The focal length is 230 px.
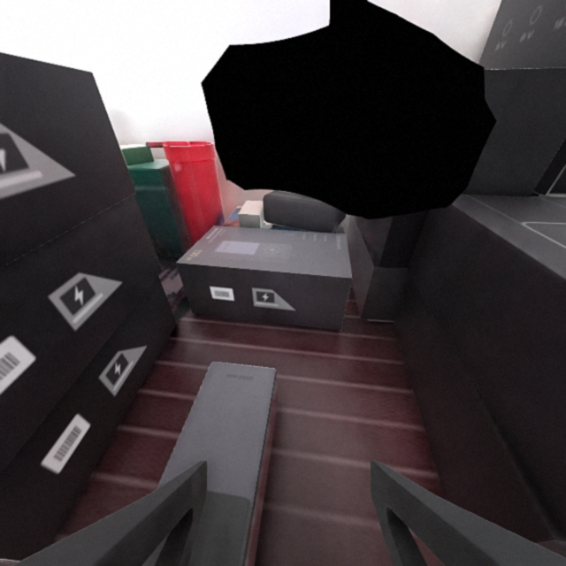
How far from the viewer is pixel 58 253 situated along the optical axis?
12.5cm

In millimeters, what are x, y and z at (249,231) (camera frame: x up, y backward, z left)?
(69, -308, 44)

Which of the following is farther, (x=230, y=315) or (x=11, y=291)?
(x=230, y=315)

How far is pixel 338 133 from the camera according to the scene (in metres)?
0.017

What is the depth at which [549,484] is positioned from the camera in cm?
9.2

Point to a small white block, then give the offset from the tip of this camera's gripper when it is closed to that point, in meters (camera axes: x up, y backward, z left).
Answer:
(254,211), offset (0.179, -0.227, 0.043)

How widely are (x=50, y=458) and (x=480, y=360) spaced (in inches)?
9.91

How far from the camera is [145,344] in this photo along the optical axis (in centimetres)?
21.5

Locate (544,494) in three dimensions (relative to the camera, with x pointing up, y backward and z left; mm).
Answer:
(-86, -93, -106)

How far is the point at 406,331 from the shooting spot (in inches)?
9.23

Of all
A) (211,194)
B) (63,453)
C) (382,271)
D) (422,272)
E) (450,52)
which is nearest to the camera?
(450,52)

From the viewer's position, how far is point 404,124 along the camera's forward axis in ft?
0.050

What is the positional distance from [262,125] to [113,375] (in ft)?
0.730

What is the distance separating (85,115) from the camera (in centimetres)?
14.0

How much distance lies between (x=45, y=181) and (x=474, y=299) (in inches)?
9.58

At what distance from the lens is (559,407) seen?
0.090m

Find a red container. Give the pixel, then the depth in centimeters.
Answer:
(197, 176), 31.5 centimeters

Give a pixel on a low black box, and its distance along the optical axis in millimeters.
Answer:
(247, 271), 235 millimeters

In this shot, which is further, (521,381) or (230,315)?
(230,315)

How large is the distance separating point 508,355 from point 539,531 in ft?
0.218
